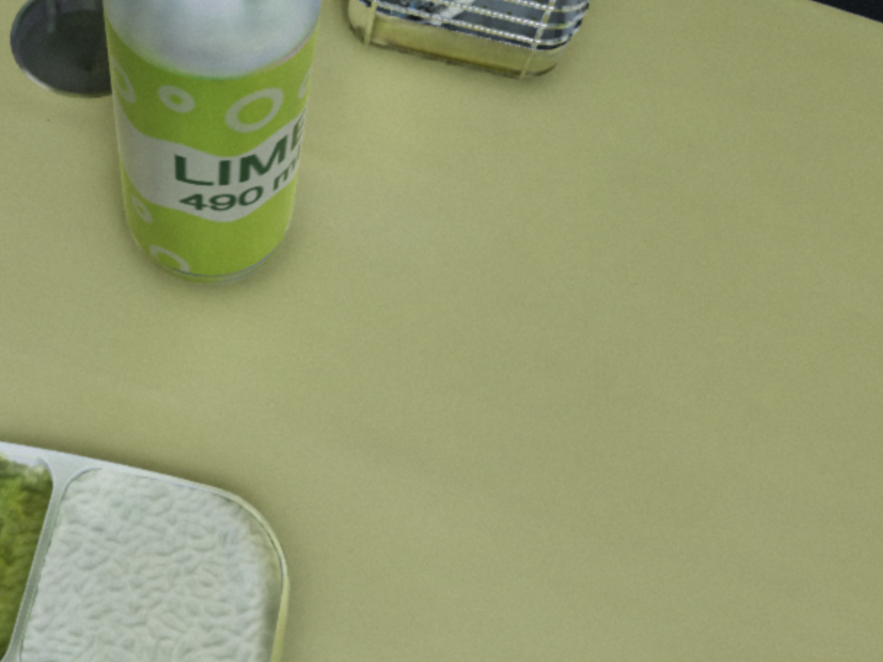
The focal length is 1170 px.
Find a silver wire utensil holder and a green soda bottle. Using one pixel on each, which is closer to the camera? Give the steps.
Silver wire utensil holder: at (501, 45), depth ~ 49.3 cm
Green soda bottle: at (214, 91), depth ~ 34.1 cm
Compare the depths: 34.1 < 49.3
Closer to the camera: green soda bottle
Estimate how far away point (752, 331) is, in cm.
47.6
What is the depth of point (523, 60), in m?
0.50
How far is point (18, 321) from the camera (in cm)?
44.3
